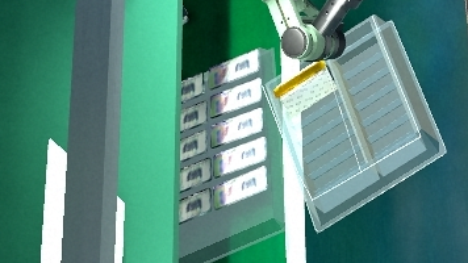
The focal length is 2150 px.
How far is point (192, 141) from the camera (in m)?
4.592
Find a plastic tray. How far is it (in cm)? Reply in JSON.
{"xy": [371, 117], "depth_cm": 439.9}
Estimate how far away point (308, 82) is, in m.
4.481
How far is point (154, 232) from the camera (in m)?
3.817
